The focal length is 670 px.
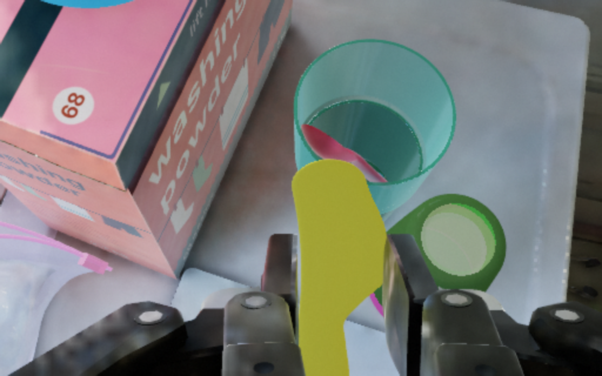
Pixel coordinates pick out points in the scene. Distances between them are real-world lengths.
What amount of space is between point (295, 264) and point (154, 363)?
42 mm

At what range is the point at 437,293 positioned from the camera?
0.417ft

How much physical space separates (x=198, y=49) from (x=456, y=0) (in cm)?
29.9

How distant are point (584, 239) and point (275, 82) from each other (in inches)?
44.28

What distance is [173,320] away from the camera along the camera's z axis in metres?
0.117

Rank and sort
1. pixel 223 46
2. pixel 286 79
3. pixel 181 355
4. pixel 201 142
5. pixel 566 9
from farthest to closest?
1. pixel 566 9
2. pixel 286 79
3. pixel 201 142
4. pixel 223 46
5. pixel 181 355

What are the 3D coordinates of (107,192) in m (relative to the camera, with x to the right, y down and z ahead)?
(-0.087, 0.002, 0.303)

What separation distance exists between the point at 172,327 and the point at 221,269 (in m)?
0.355

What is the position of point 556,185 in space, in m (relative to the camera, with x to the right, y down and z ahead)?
(0.188, -0.002, 0.496)

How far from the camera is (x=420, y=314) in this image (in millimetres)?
133

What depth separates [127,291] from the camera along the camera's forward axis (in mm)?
459

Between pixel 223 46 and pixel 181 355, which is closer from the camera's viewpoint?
pixel 181 355

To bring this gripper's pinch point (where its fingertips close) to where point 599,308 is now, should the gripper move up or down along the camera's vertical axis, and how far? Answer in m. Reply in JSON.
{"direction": "down", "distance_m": 0.229}

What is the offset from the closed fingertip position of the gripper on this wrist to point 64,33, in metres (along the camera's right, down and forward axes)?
(-0.107, -0.084, 0.105)

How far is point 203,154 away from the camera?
1.323ft

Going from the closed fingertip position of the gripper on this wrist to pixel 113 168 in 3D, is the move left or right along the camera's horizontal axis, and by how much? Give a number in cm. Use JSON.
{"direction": "left", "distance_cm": 8.3}

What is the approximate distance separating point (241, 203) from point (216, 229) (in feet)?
0.085

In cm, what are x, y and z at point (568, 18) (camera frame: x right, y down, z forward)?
(21.7, -13.8, 54.7)

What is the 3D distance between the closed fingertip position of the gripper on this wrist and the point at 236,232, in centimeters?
31.1

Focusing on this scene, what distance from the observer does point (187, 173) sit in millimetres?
379

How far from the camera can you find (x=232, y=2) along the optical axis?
34.4 cm

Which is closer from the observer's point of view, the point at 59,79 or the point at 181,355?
the point at 181,355

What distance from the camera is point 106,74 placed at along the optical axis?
269 millimetres

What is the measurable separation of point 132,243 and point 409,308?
0.295 metres

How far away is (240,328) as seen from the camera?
0.376 ft

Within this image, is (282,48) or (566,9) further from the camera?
(566,9)

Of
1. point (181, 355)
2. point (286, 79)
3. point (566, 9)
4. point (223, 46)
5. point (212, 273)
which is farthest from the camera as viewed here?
point (566, 9)
